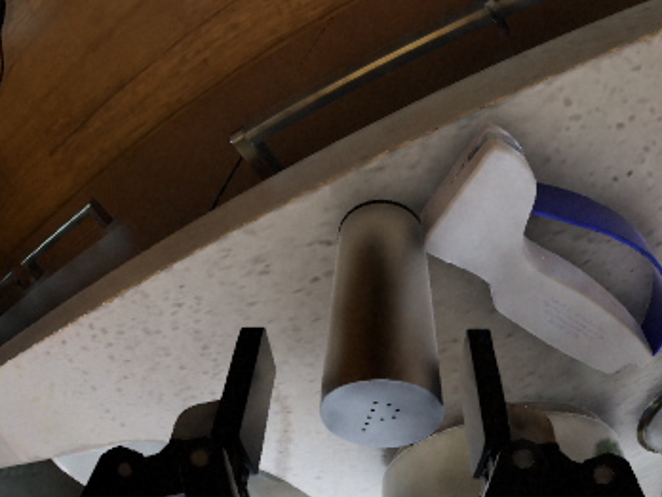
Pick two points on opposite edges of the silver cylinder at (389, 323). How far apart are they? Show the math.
Actual size ≈ 3.0 cm
Opposite edges: (327, 323), (433, 323)
Size in the image = 433 - 327 = 106 px
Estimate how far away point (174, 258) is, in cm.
19.6
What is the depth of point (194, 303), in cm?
20.4
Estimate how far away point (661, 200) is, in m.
0.171
